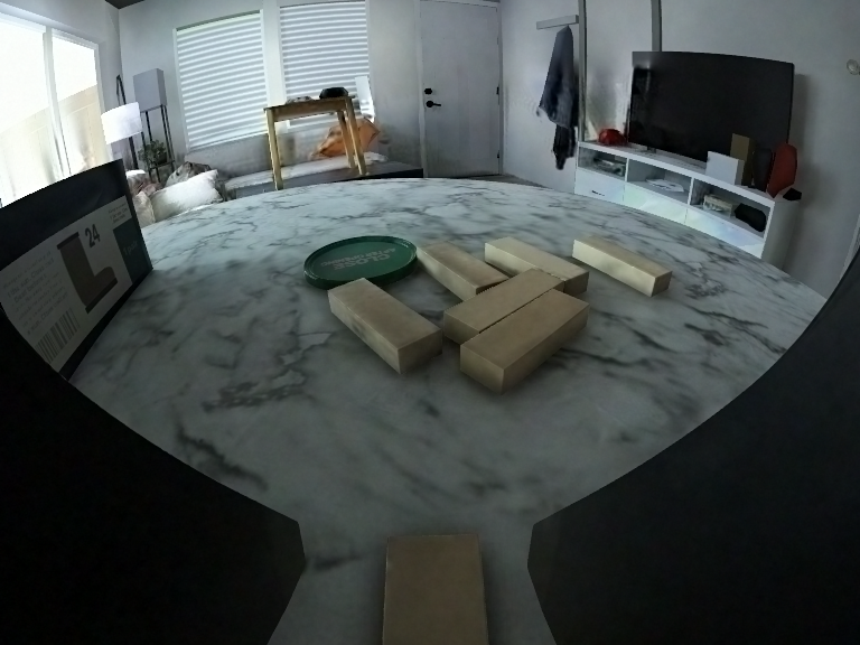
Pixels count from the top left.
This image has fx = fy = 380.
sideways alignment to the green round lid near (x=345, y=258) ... 61 mm left
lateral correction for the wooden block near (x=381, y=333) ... 19 mm left
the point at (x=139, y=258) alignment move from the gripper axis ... 272 mm left and 87 mm up
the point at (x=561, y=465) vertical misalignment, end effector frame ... 12 mm down
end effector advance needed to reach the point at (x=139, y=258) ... 228 mm
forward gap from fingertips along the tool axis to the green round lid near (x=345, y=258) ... 223 mm
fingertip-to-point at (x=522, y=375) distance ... 109 mm
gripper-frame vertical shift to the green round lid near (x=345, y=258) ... 75 mm up
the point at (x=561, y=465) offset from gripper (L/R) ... 50 mm right
